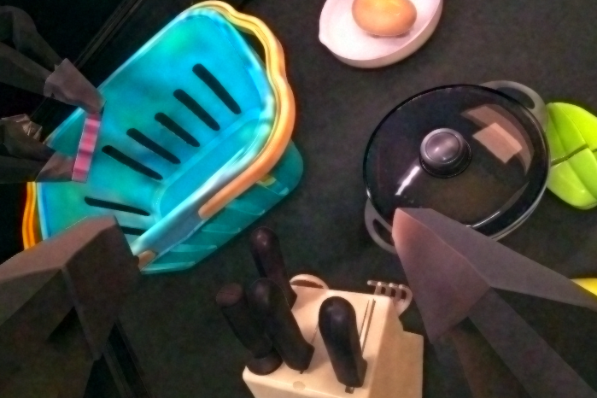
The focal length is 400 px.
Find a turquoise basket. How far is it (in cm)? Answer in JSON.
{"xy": [206, 207], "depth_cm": 28.5}
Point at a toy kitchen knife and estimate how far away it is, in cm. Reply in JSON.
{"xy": [292, 342], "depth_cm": 19.4}
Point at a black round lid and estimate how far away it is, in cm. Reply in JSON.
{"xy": [465, 163], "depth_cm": 26.0}
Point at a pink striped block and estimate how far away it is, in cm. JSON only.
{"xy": [82, 155], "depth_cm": 25.2}
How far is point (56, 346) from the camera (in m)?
0.077
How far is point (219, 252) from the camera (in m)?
0.418
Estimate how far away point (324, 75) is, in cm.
42.6
